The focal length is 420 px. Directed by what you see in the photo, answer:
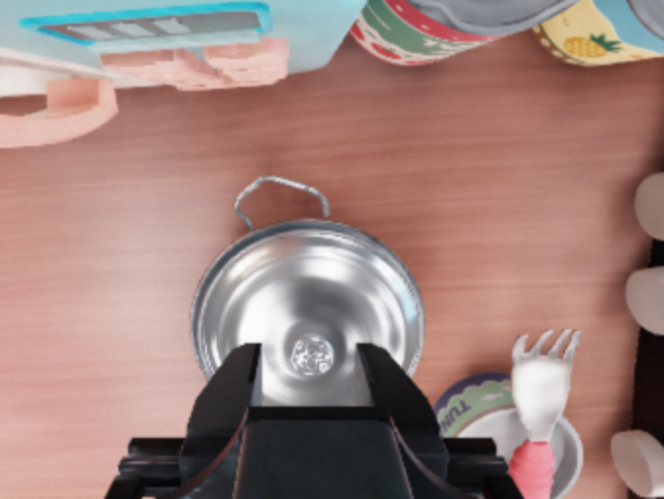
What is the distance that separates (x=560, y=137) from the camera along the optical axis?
0.647ft

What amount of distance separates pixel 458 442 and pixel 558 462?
0.473 ft

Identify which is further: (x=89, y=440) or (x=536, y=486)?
(x=89, y=440)

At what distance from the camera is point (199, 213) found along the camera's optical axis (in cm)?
19.5

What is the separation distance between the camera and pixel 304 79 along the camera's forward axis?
7.08 inches

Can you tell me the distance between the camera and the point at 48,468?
0.234 metres

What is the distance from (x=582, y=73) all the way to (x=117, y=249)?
0.224 meters

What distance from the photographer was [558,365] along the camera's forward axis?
0.195 meters

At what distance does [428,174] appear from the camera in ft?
0.648

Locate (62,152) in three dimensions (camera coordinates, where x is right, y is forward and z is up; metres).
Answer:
(-0.122, 0.181, 0.044)

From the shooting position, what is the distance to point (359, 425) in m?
0.080

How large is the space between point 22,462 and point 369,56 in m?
0.283

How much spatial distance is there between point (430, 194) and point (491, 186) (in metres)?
0.028

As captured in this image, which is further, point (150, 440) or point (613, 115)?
point (613, 115)

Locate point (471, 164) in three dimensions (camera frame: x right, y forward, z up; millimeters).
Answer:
(63, 198, 39)

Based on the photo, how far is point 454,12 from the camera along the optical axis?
10.6 centimetres
